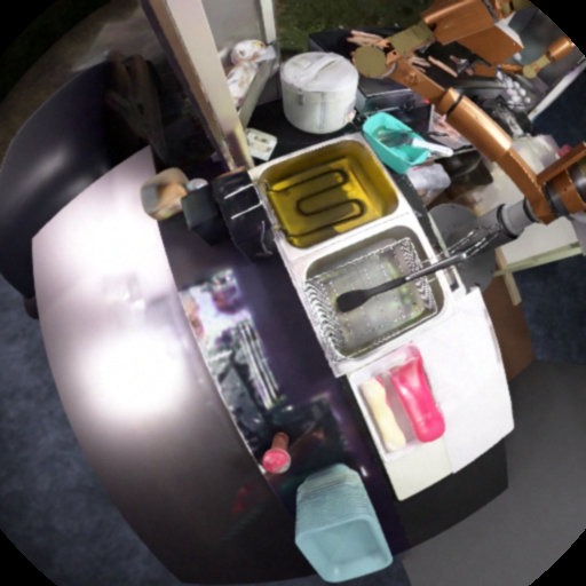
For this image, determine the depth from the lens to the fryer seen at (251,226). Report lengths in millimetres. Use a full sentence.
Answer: The fryer seen at (251,226) appears at a camera distance of 527 mm.
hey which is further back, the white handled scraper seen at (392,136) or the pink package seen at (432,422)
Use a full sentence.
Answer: Seen from the camera, of the white handled scraper seen at (392,136) and the pink package seen at (432,422) the further one is the white handled scraper.
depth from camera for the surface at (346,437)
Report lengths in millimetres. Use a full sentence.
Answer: The estimated depth of the surface at (346,437) from the camera is 654 mm.
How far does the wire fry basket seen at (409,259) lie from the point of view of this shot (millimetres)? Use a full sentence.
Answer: From the look of it, the wire fry basket seen at (409,259) is 612 mm from the camera.
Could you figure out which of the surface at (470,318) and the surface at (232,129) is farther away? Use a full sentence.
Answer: Of the two, the surface at (470,318) and the surface at (232,129), the farther is the surface at (470,318).
